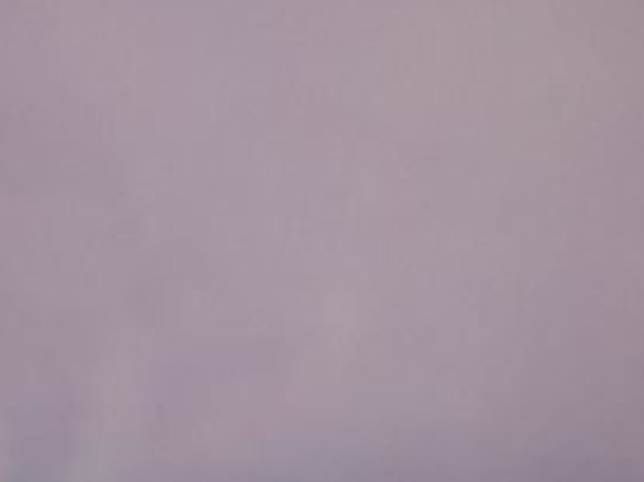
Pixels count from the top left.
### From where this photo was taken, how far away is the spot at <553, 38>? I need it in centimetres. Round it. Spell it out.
six centimetres

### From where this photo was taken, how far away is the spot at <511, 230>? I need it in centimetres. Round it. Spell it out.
seven centimetres

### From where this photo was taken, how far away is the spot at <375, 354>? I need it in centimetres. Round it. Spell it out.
eight centimetres

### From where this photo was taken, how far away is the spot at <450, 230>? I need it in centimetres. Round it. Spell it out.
seven centimetres

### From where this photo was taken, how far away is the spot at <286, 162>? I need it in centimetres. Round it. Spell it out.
seven centimetres

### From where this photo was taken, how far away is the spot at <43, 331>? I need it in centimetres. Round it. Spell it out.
eight centimetres

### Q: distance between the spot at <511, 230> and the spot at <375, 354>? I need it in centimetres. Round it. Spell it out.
two centimetres

